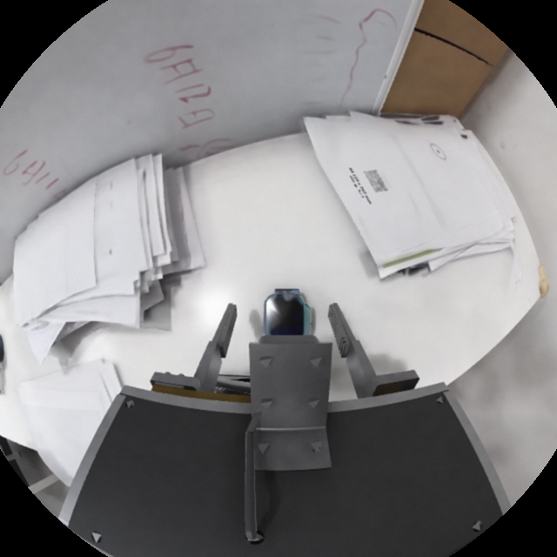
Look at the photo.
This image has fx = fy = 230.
Next: pixel (85, 278) or pixel (282, 445), which is closer to the camera? Format: JSON -> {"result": "pixel (282, 445)"}
Q: distance between pixel (95, 410) and pixel (85, 278) in m? Format: JSON -> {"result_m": 0.183}
Tell me how far into the scene pixel (230, 436) sits, measured from the camera. Give it in m. Format: JSON -> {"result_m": 0.068}
Tell me which of pixel (383, 345) and pixel (287, 172) is more distant from the lens. Format: JSON -> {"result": "pixel (287, 172)"}
Distance of pixel (95, 410) from the lens in m? Format: JSON -> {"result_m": 0.194}
how far is pixel (282, 445) from pixel (230, 436) in real life
Give it in m. Format: JSON -> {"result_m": 0.020}
